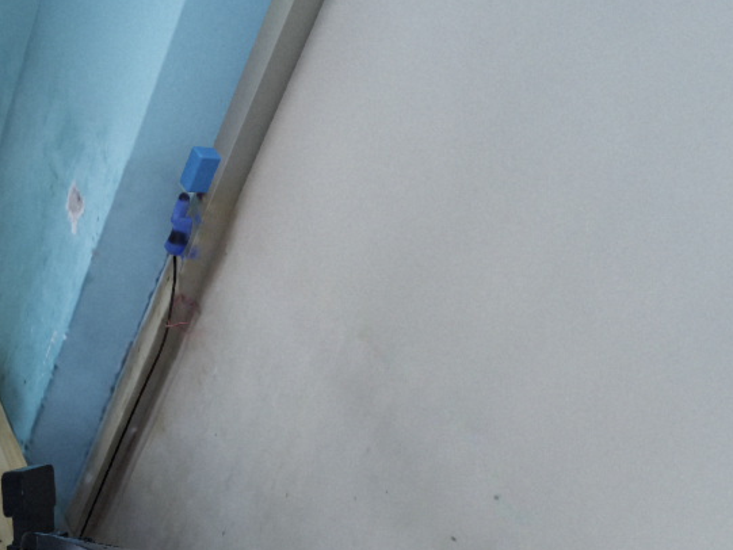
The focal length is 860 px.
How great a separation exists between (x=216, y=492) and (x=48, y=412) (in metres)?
0.295

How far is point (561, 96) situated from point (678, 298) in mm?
213

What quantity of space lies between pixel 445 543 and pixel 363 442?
0.149 metres

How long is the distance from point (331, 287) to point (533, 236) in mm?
296

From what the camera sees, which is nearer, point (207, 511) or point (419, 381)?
point (419, 381)

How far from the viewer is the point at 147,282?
121.8 cm

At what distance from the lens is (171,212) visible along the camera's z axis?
3.795ft

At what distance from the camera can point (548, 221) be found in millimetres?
794

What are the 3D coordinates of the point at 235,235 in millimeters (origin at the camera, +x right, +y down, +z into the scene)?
(-177, -54, 1157)

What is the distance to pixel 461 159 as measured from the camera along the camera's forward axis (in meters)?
0.867

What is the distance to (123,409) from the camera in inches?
51.47

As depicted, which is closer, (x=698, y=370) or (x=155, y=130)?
(x=698, y=370)

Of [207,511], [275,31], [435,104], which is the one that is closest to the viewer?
[435,104]

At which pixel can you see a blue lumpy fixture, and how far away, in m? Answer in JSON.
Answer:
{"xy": [174, 241], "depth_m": 1.133}

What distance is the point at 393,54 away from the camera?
3.056ft

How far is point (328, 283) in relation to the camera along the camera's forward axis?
1.022 meters

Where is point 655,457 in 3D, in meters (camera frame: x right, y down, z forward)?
(0.244, 0.154, 0.725)

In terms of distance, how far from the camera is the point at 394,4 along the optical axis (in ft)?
3.043
